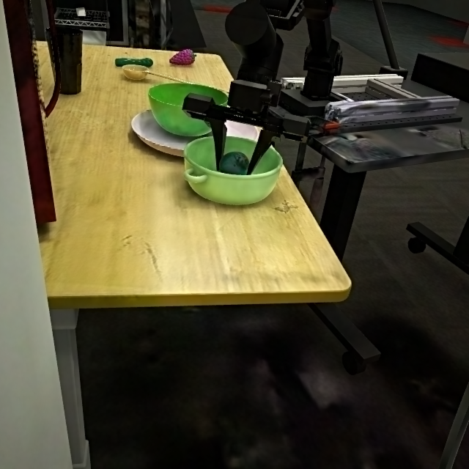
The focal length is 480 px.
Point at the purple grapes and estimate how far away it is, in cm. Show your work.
Location: (188, 57)
Opposite edges: (171, 57), (194, 57)
Size in pixels = 194 - 171 = 23 px
Physical size ≈ 6.7 cm
Distance from the camera = focal length × physical size / size in pixels = 480 × 6.7 / 23 = 139.8 cm
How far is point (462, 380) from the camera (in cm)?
159.6
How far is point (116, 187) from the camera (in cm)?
73.8
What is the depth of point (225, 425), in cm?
135.5
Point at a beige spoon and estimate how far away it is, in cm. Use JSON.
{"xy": [133, 72], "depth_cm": 120.9}
